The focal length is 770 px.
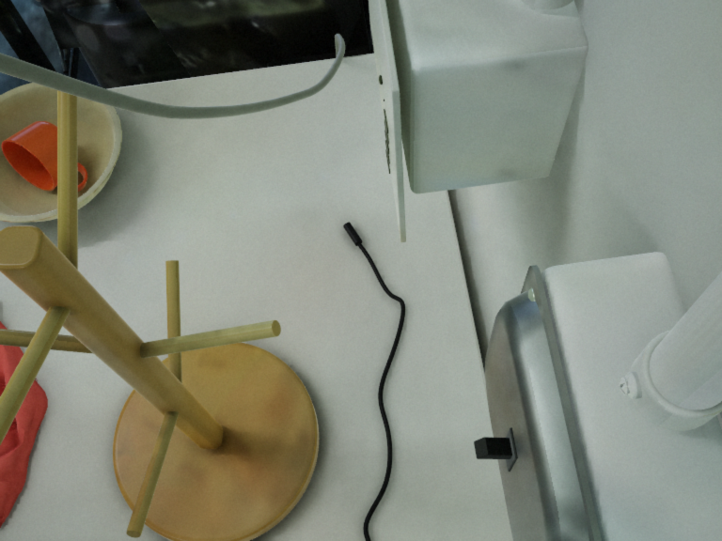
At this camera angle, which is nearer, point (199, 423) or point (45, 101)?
point (199, 423)

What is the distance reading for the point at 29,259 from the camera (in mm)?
306

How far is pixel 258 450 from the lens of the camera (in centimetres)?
60.3

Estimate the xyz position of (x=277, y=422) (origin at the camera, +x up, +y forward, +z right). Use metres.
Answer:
(-0.120, 0.612, -0.066)

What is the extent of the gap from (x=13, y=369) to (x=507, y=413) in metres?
0.503

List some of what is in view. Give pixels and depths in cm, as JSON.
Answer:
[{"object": "black cable", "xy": [353, 232], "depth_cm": 69.3}, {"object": "wooden mug tree", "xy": [241, 422], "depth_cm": 61.3}]

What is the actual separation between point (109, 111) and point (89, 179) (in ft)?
0.224

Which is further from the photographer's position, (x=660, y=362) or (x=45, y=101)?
(x=45, y=101)

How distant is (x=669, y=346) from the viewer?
0.211 metres

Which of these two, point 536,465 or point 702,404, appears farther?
point 536,465

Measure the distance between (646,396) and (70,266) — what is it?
239 mm

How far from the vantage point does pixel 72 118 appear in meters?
0.352

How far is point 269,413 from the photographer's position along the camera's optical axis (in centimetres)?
61.5

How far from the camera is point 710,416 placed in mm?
223

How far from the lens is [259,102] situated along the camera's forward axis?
437 millimetres

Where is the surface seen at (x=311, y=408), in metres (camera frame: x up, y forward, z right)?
(-0.110, 0.616, -0.039)

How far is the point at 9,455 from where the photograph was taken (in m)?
0.616

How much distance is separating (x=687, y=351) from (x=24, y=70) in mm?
207
